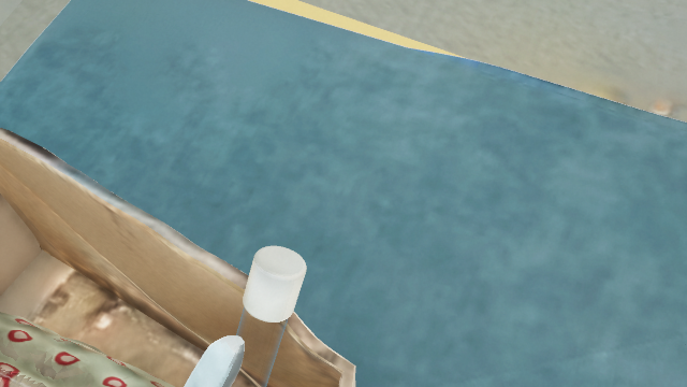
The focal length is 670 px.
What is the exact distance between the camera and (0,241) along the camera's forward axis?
389 millimetres

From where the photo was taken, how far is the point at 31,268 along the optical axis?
0.422 metres

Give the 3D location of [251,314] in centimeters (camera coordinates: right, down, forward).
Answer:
(-3.2, 4.2, 23.1)

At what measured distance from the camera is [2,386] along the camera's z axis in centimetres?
29.7

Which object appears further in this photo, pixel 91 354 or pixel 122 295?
pixel 122 295

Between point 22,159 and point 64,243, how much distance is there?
89mm

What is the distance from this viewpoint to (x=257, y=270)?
0.737ft

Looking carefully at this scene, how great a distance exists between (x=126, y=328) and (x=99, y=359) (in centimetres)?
6.9

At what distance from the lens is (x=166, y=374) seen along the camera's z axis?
390 millimetres

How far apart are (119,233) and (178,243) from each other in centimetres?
4.3

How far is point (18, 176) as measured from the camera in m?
0.314

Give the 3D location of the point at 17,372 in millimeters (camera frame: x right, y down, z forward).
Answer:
(-146, 80, 300)

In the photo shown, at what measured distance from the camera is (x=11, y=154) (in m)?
0.292

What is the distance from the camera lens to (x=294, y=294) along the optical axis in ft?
0.752

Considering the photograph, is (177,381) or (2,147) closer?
(2,147)

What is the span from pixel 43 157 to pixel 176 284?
0.252 ft

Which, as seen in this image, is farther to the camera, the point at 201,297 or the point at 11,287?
the point at 11,287
